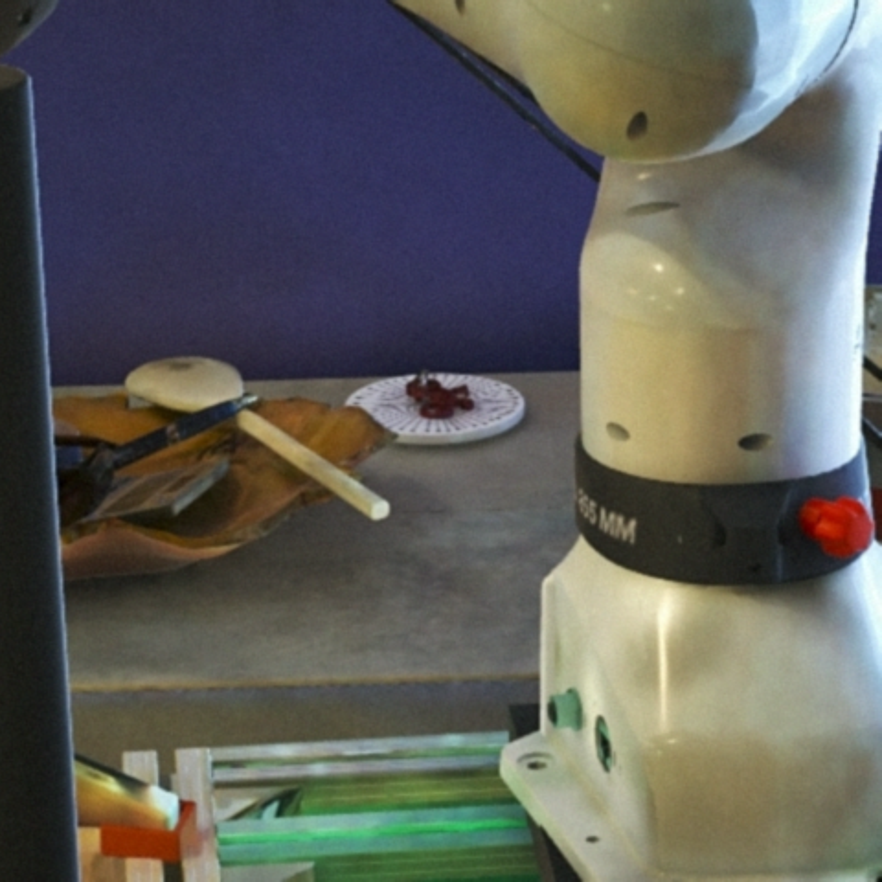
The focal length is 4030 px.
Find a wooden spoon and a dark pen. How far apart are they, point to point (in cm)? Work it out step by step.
Wooden spoon: at (221, 381), depth ≈ 223.7 cm
Dark pen: at (173, 436), depth ≈ 214.6 cm
Difference in the image plane ≈ 3.9 cm
Depth difference = 223.7 − 214.6 = 9.1 cm
Straight-line distance = √(difference in the image plane² + depth difference²) = √(3.9² + 9.1²) = 9.9 cm
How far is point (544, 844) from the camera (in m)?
1.61
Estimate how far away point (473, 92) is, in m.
2.35
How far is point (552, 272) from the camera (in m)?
2.39
